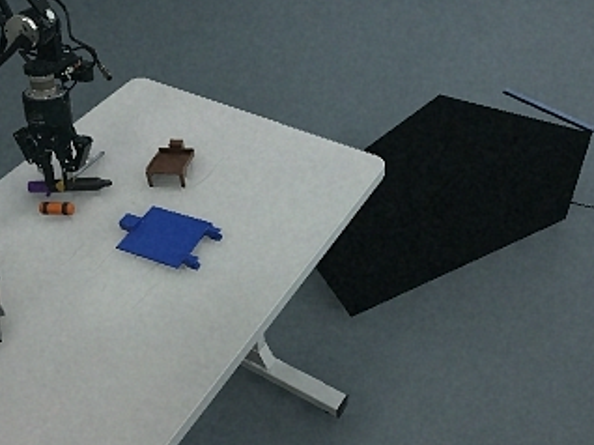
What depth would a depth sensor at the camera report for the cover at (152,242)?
1090 millimeters

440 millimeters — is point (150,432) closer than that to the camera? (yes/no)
no

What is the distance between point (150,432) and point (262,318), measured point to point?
222 millimeters

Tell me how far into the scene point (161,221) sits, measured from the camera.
1124 millimeters

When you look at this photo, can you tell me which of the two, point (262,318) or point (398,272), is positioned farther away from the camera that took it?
point (398,272)

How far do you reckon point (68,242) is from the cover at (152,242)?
145 millimeters

